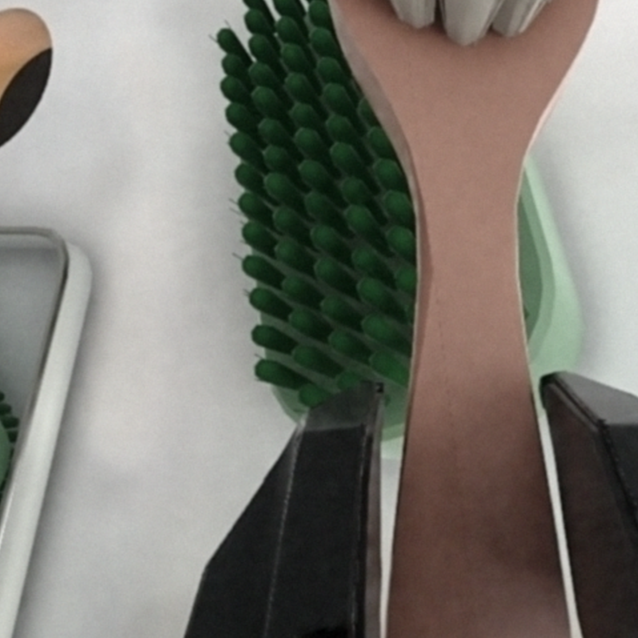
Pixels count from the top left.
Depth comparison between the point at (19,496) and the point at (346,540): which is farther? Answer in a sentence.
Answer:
The farther one is the point at (19,496).
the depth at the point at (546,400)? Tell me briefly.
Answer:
Maybe 105 mm.
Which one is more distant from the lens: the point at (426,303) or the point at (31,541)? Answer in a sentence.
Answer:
It would be the point at (31,541).
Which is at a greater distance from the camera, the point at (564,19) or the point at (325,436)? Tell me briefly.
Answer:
The point at (564,19), I'd say.
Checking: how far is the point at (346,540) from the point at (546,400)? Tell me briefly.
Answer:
About 47 mm apart.
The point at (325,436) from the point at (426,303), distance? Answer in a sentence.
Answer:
It's about 27 mm.
